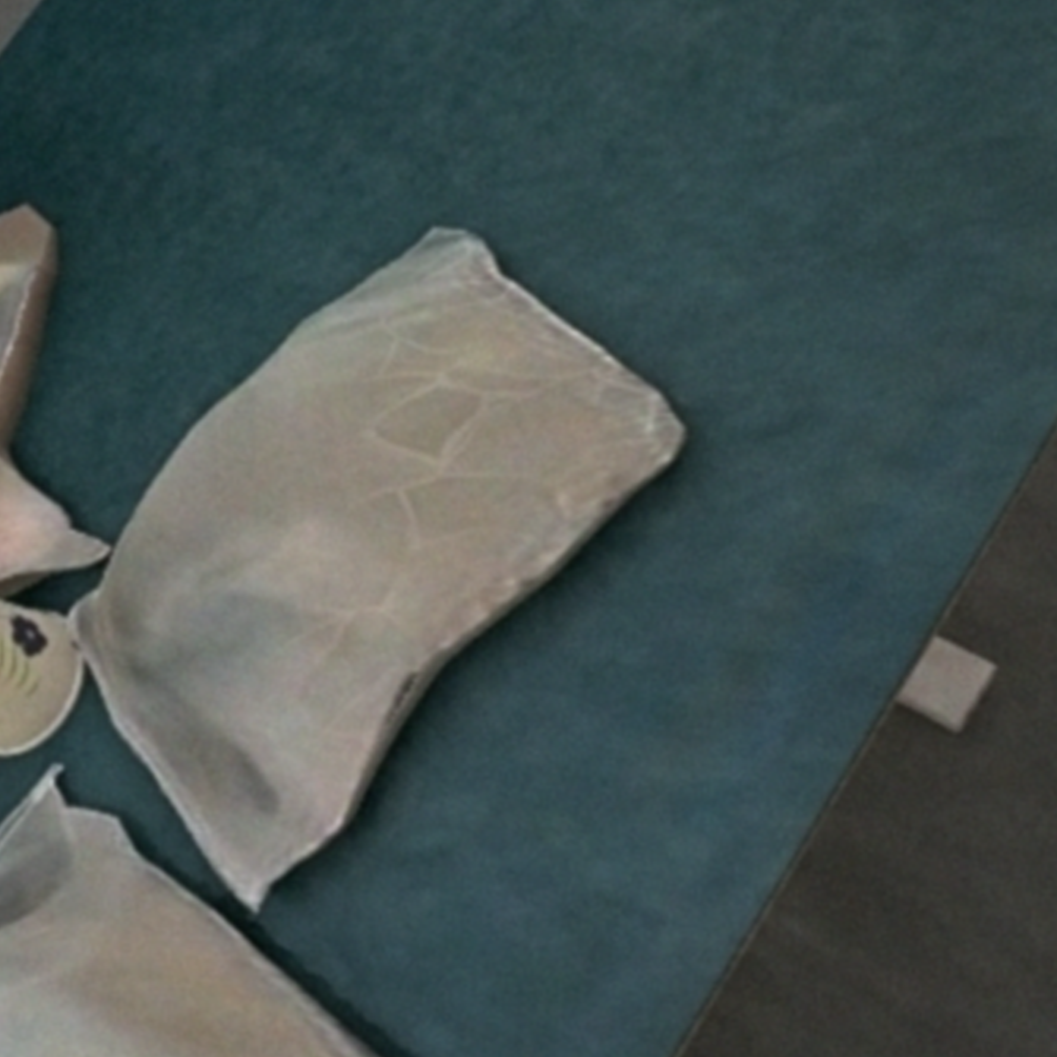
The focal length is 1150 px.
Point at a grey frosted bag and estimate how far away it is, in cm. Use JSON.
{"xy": [253, 702], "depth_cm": 46.9}
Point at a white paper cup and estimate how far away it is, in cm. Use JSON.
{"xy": [11, 692], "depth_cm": 51.5}
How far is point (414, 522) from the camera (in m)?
0.468
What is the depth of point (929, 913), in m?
1.053
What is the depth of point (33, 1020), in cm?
43.8
